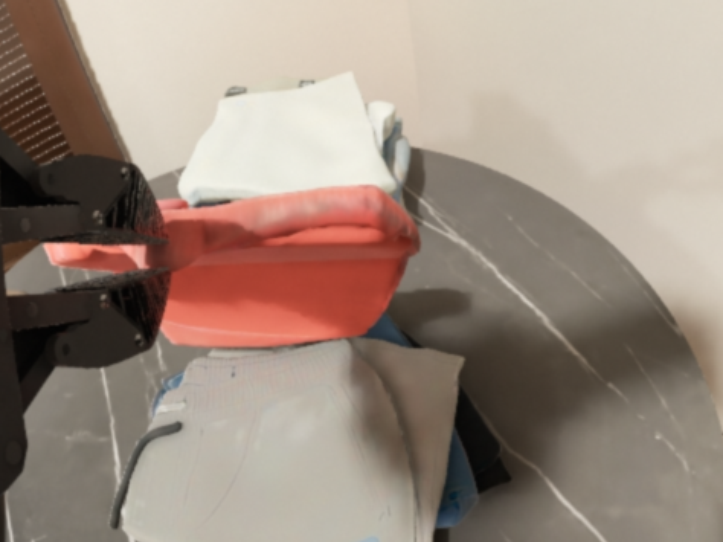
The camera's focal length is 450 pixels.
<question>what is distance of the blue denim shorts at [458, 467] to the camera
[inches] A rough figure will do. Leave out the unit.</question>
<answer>13</answer>
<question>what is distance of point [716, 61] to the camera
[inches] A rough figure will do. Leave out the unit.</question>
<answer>19</answer>
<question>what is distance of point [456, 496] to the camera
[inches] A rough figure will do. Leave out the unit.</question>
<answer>12</answer>
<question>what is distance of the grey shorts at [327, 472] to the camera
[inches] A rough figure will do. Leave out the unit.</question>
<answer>13</answer>
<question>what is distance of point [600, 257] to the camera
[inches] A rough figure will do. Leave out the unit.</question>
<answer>22</answer>
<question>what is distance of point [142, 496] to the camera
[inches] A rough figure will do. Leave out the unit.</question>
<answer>12</answer>
